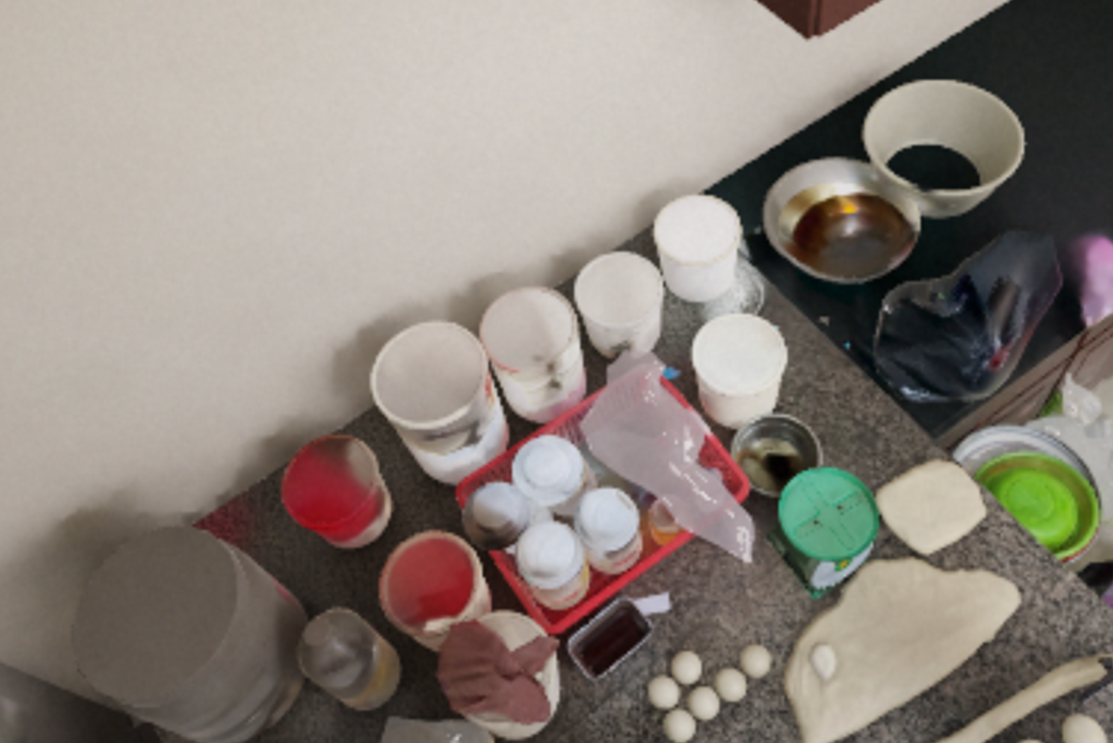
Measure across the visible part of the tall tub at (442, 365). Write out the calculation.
Physical size ≈ 20.5 cm
Edges: (396, 430), (488, 367)
Apparent size = √((488 - 396)² + (430 - 367)²) = 112 px
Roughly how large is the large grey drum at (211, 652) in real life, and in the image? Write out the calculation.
Physical size ≈ 42.0 cm
Edges: (99, 568), (286, 708)
Apparent size = √((286 - 99)² + (708 - 568)²) = 234 px
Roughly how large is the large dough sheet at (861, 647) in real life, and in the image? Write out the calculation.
Physical size ≈ 42.0 cm
Edges: (787, 694), (985, 570)
Apparent size = √((985 - 787)² + (694 - 570)²) = 234 px
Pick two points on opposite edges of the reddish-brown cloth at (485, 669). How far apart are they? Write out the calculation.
Physical size ≈ 16.9 cm
Edges: (438, 660), (538, 679)
Apparent size = √((538 - 438)² + (679 - 660)²) = 102 px
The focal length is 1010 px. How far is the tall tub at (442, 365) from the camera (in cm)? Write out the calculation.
Depth = focal length × physical size / apparent size = 1010 × 20.5 / 112 = 184.9 cm
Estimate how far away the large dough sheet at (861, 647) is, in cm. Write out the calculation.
Depth = focal length × physical size / apparent size = 1010 × 42.0 / 234 = 181.3 cm
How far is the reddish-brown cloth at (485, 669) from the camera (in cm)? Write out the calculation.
Depth = focal length × physical size / apparent size = 1010 × 16.9 / 102 = 167.3 cm
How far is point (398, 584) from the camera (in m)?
1.79
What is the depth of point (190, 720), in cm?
165.5
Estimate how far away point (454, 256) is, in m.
2.06
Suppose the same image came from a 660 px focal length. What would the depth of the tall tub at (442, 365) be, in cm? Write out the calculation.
Depth = focal length × physical size / apparent size = 660 × 20.5 / 112 = 120.8 cm
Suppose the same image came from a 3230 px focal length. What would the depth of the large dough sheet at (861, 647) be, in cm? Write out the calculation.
Depth = focal length × physical size / apparent size = 3230 × 42.0 / 234 = 579.7 cm
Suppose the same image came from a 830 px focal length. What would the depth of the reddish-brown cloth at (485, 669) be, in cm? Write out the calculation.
Depth = focal length × physical size / apparent size = 830 × 16.9 / 102 = 137.5 cm
